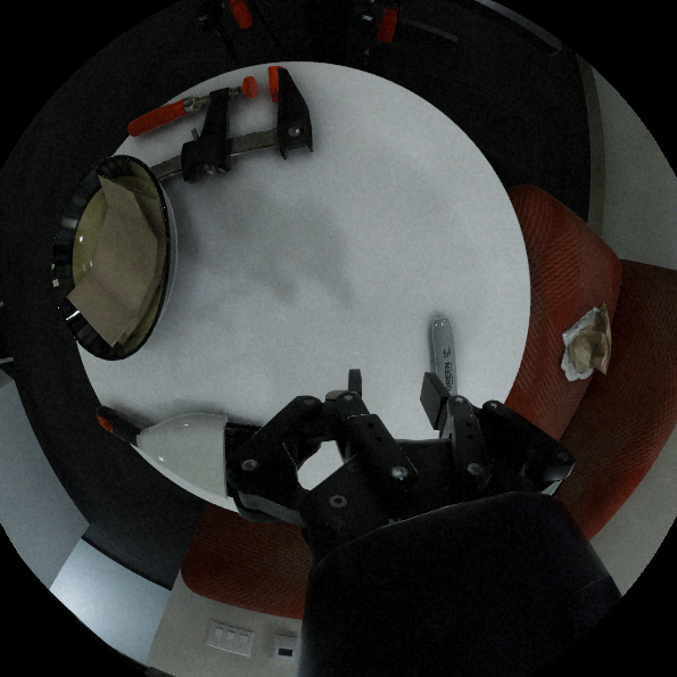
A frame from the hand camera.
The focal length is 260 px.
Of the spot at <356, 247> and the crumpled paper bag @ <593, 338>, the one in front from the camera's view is the spot at <356, 247>.
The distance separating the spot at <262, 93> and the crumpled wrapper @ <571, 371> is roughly 90.1cm.
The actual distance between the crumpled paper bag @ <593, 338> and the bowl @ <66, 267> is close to 110.7cm.
